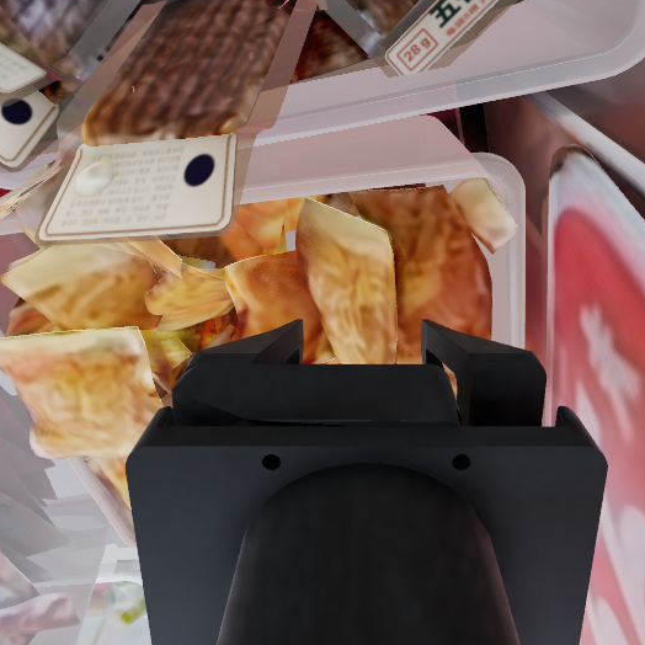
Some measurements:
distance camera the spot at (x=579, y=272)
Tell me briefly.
18.7 cm or so.
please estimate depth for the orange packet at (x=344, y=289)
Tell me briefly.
23.4 cm from the camera.
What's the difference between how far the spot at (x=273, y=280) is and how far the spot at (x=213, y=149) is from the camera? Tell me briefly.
10.3 cm, approximately.
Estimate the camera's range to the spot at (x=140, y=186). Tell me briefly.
Looks like 13.5 cm.
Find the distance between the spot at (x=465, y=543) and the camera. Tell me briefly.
Estimated at 10.1 cm.
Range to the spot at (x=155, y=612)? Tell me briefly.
Around 13.3 cm.
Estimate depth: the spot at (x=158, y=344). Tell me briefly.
It's roughly 33.5 cm from the lens.
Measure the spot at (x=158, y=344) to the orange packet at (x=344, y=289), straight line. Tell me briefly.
It comes to 15.8 cm.
